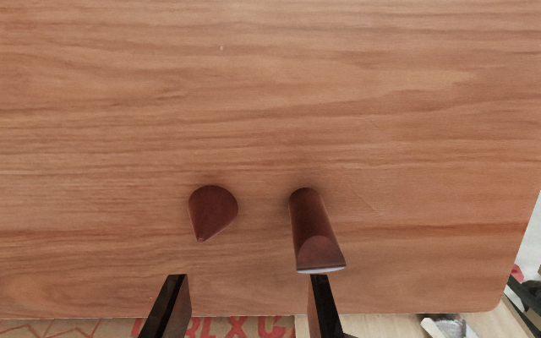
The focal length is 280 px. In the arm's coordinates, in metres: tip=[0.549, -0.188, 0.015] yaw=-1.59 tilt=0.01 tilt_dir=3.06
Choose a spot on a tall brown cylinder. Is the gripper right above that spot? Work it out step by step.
Tall brown cylinder: pixel (308, 225)
Where the gripper would land: (258, 183)
Gap right in the image ≈ 0.031 m
Gap up in the image ≈ -0.003 m
Image right, in the arm's axes = (cos(yaw), sin(yaw)) = (cos(-1.59), sin(-1.59)) = (-0.019, -1.000)
Image up, in the arm's axes = (-sin(yaw), cos(yaw)) = (1.000, -0.019)
Move = gap right · image right + gap up · image up = 0.031 · (-0.019, -1.000) + (-0.003) · (1.000, -0.019) = (-0.004, -0.031) m
Target = tip + move = (0.549, -0.188) + (-0.004, -0.031) = (0.545, -0.219) m
Length of the move = √((-0.004)² + (-0.031)²) = 0.031 m
Lined up (within 0.02 m)? 0.031 ≥ 0.02, so no
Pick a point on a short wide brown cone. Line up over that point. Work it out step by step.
Short wide brown cone: pixel (211, 215)
Where the gripper would land: (258, 183)
Gap right in the image ≈ -0.032 m
Gap up in the image ≈ -0.013 m
Image right, in the arm's axes = (cos(yaw), sin(yaw)) = (cos(-1.59), sin(-1.59)) = (-0.019, -1.000)
Image up, in the arm's axes = (-sin(yaw), cos(yaw)) = (1.000, -0.019)
Move = gap right · image right + gap up · image up = -0.032 · (-0.019, -1.000) + (-0.013) · (1.000, -0.019) = (-0.012, 0.032) m
Target = tip + move = (0.549, -0.188) + (-0.012, 0.032) = (0.537, -0.156) m
Length of the move = √((-0.012)² + 0.032²) = 0.034 m
Lined up already (within 0.02 m)? 0.034 ≥ 0.02, so no
